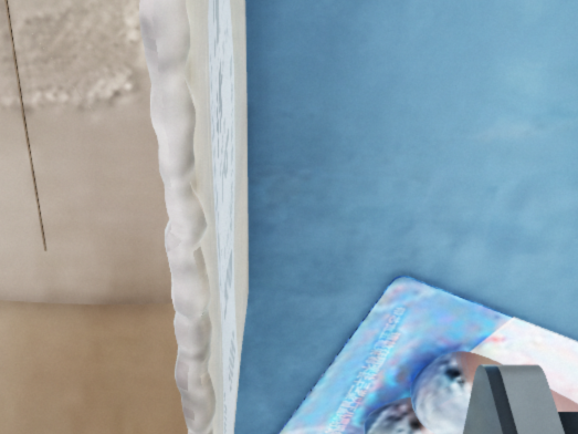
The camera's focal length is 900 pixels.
Compare the depth of point [122, 72] and point [79, 305]; which is closer to the camera? Answer: Going with point [122, 72].
Where along the depth axis is point [157, 268], counting from the camera in centimeters? Answer: Estimated at 29.8 cm.
How far does point [129, 336] lie from the point of view of this shot in centimeters? Answer: 29.6 cm from the camera.
Depth of point [41, 182] from the viewer in centimeters? Answer: Roughly 27.7 cm.
